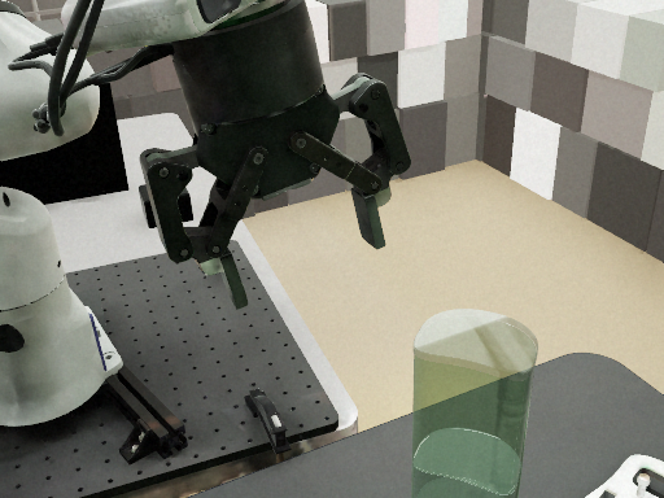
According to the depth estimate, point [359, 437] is 32.2 inches from the camera.
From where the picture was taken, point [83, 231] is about 50.6 inches away.
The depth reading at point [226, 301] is 41.6 inches.
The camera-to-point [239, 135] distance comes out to 15.5 inches.
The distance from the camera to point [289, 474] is 30.5 inches.
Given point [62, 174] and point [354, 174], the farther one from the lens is point [62, 174].
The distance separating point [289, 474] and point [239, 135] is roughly 19.1 inches.
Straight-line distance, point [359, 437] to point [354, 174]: 18.3 inches.
